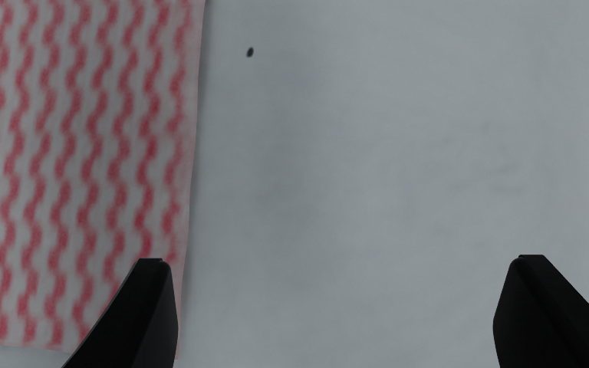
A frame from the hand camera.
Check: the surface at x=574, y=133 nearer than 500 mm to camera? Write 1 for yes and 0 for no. 1
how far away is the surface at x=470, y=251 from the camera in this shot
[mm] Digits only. 266
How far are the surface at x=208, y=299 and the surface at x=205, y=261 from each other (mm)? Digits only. 19
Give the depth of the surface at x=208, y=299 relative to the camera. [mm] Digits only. 288
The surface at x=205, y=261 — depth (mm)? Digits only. 290
